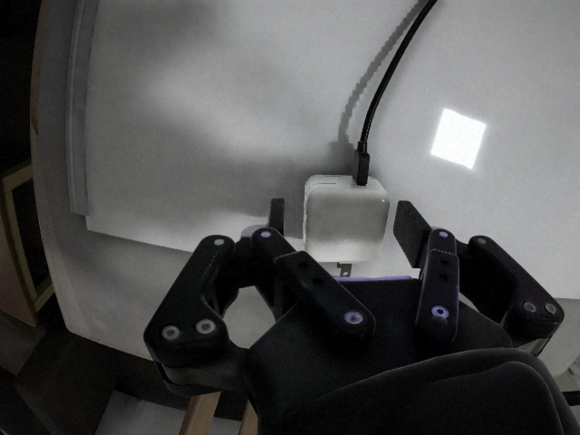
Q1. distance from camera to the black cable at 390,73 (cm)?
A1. The camera sees the black cable at 390,73 at a depth of 13.6 centimetres.

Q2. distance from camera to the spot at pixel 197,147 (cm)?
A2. The camera sees the spot at pixel 197,147 at a depth of 16.4 centimetres.

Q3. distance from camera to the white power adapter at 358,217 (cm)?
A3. The camera sees the white power adapter at 358,217 at a depth of 15.4 centimetres.

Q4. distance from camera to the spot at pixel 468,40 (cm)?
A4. The camera sees the spot at pixel 468,40 at a depth of 13.5 centimetres.

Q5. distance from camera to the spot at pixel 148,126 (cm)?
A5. The camera sees the spot at pixel 148,126 at a depth of 15.8 centimetres.

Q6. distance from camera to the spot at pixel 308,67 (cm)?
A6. The camera sees the spot at pixel 308,67 at a depth of 14.6 centimetres.

